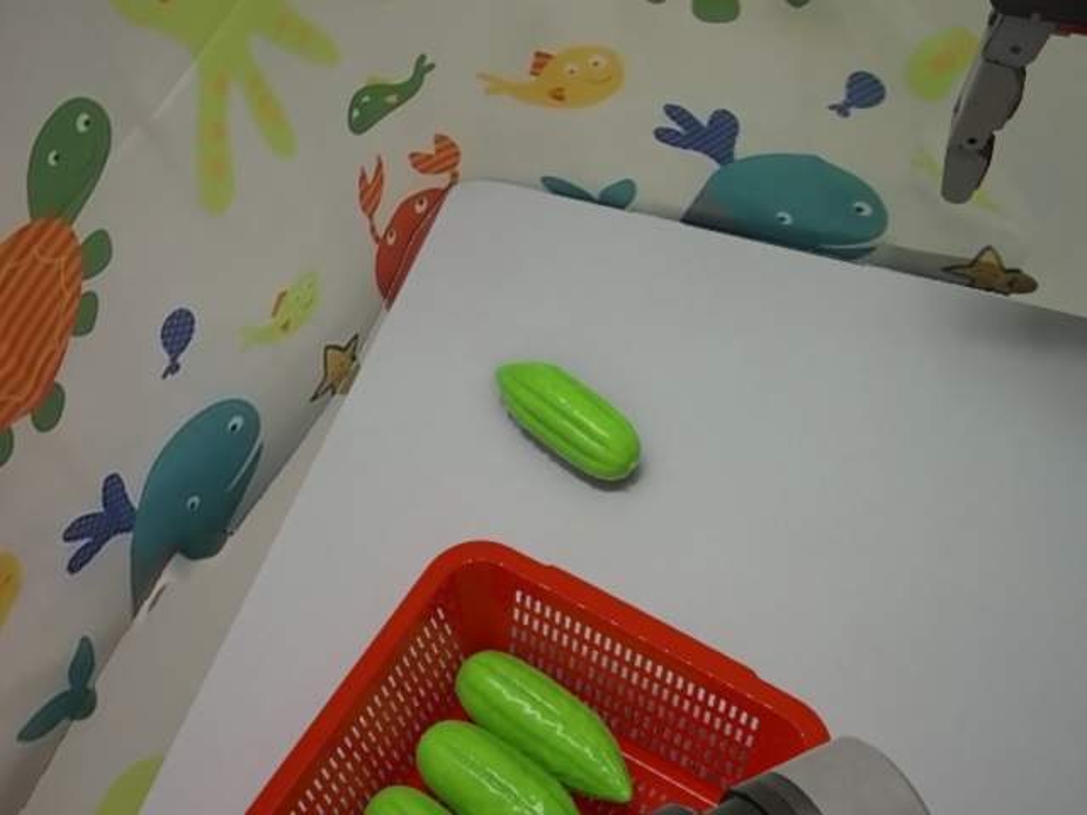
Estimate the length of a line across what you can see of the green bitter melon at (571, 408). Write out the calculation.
Actual size ≈ 5.0 cm
Endpoints: (545, 444), (588, 387)
Apparent size = √((588 − 545)² + (444 − 387)²) = 71 px
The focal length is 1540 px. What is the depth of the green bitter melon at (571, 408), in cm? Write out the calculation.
Distance from the camera = focal length × actual size ÷ apparent size = 1540 × 5.0 ÷ 71 = 108.5 cm
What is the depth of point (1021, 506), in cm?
105.2
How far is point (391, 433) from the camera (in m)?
1.106
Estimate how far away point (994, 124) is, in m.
0.927
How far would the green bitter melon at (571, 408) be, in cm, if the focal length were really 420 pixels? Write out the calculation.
Distance from the camera = focal length × actual size ÷ apparent size = 420 × 5.0 ÷ 71 = 29.6 cm
